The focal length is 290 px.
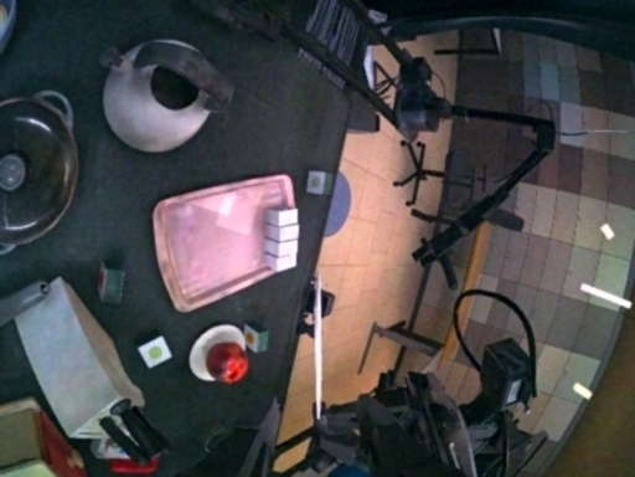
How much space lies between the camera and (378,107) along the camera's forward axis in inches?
22.21

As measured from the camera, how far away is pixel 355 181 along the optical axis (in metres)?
1.899

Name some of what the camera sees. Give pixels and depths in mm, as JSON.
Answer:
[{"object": "toy sharpening steel", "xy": [135, 426], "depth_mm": 162}, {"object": "white knife block", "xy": [88, 394], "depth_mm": 155}, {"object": "white kettle", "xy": [176, 83], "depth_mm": 268}, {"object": "small green block", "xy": [254, 337], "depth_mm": 417}, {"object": "pink tray", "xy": [221, 263], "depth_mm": 378}]

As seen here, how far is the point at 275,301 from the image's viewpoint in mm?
479

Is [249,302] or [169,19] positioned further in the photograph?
[249,302]

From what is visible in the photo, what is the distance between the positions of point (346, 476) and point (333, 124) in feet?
4.678

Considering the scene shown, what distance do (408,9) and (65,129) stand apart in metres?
0.630

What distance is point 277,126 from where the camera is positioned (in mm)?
398

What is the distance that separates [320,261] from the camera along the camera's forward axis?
70.97 inches

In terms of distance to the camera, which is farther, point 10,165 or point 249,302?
point 249,302

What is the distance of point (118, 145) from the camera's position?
0.793ft

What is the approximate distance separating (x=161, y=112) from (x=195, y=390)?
0.395 metres

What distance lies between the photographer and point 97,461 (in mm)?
246

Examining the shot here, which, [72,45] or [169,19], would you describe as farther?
[169,19]

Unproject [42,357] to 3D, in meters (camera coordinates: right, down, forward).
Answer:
(-0.244, 0.105, 0.154)

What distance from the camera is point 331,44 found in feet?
1.426

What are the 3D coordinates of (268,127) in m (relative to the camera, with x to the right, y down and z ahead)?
(-0.071, -0.160, 0.387)

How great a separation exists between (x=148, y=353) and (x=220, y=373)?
0.102m
